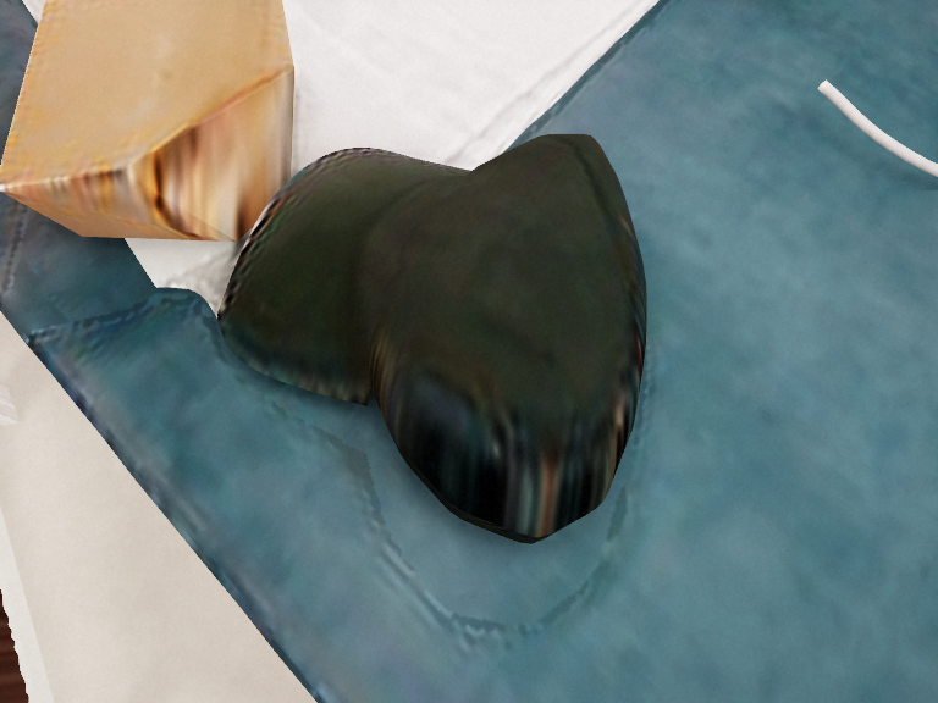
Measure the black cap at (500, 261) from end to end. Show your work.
Physical size: about 17.6 cm
Opposite edges: (385, 422), (591, 136)
Size in the image = sqrt((591 - 385)^2 + (422 - 136)^2) = 352 px
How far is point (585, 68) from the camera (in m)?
0.416
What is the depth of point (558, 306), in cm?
27.4
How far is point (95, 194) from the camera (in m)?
0.325
